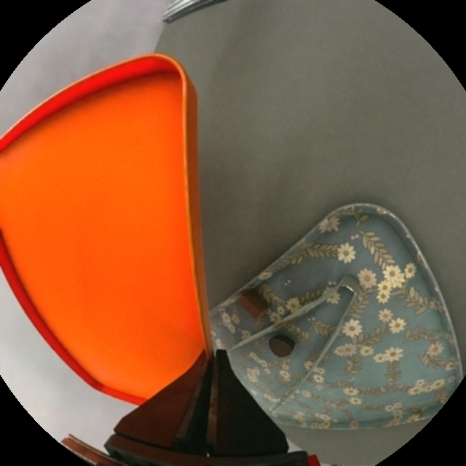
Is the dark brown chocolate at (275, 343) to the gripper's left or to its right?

Right.

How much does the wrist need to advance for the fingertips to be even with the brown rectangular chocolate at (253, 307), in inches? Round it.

Roughly 4in.

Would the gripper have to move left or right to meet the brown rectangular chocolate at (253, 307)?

Right.

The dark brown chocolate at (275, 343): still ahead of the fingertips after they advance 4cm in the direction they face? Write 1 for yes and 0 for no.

1

